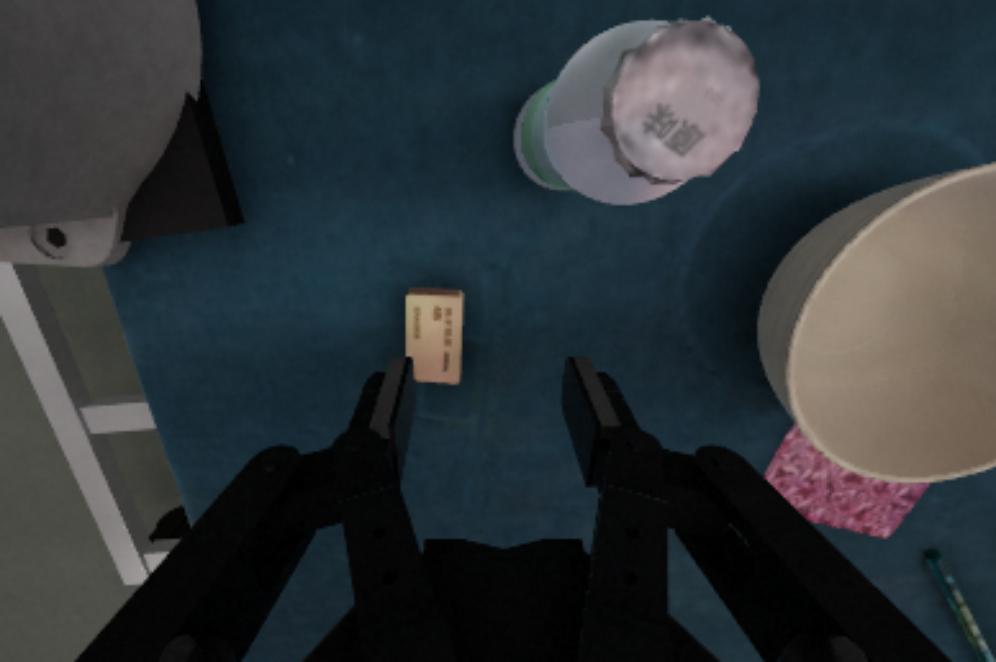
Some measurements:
Query: With a tolerance of 4.5 centimetres, is the gripper pointed at the cream eraser block? (yes/no)
Result: Yes.
Query: How deep is the cream eraser block relative to the fingertips, in the gripper's pointing direction?
Result: 5 centimetres.
Query: Quick one: lateral offset from the jaws to the green patterned pencil?
Result: 27 centimetres to the right.
